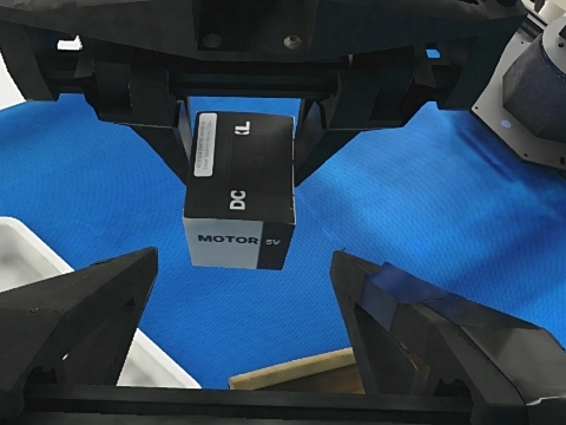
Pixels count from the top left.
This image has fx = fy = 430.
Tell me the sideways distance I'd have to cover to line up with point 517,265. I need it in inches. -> 11.6 in right.
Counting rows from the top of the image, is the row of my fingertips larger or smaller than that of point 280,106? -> The row number is larger for the fingertips.
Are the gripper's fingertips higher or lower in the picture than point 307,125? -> In the picture, the gripper's fingertips appear lower than point 307,125.
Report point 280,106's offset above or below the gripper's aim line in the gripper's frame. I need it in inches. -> Shift 1.9 in down.
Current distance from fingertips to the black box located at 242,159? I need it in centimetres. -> Close to 5.0 cm.
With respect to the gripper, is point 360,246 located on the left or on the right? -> The answer is right.
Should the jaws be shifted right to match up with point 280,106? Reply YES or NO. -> YES
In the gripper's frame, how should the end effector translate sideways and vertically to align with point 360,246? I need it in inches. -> Go 4.9 in right and 6.3 in down.
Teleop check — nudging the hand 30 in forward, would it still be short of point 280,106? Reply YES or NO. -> NO
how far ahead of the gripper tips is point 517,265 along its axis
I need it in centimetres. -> Looks like 25.0 cm.
